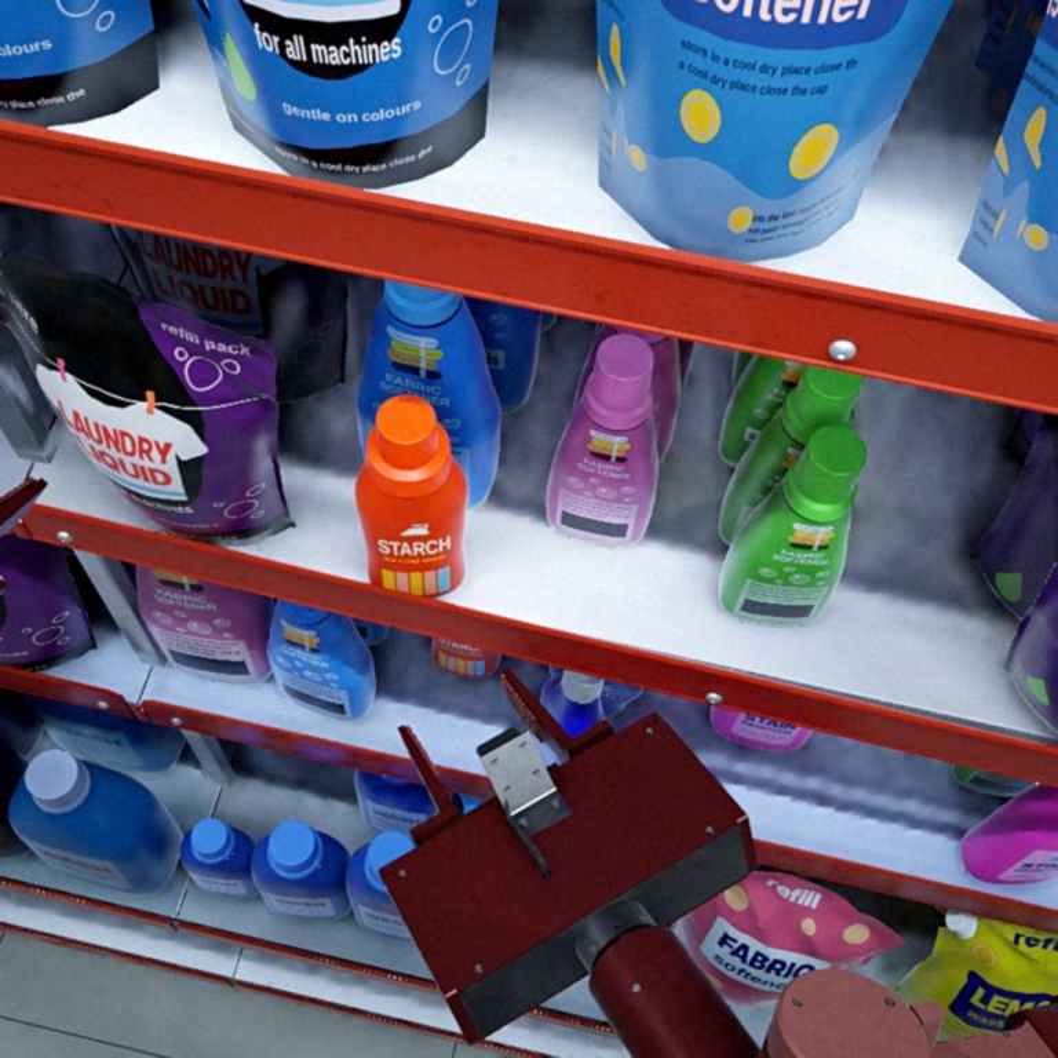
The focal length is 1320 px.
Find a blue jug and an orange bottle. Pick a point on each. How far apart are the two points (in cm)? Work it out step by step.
Blue jug: pixel (55, 788), depth ≈ 112.0 cm
Orange bottle: pixel (427, 489), depth ≈ 65.4 cm
Offset across the image ≈ 42.6 cm
Depth offset = 112.0 - 65.4 = 46.6 cm
Total distance = √(offset across the image² + depth offset²) = √(42.6² + 46.6²) = 63.1 cm
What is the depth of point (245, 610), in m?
0.96
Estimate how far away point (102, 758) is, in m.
1.35
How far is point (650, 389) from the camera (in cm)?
67.8
